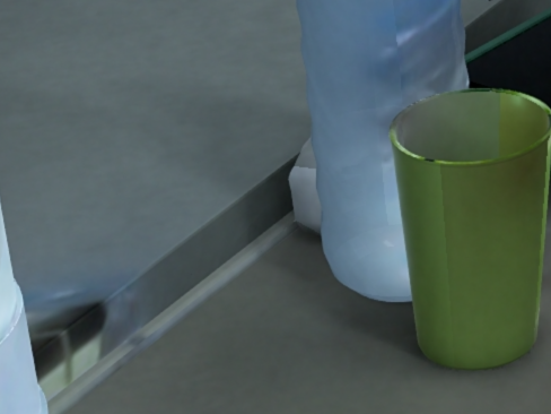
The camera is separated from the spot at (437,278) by 1.22 meters.
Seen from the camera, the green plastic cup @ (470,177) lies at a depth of 1.18 meters.
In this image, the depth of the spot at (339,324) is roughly 1.29 meters.
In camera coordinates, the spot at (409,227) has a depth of 1.22 meters.
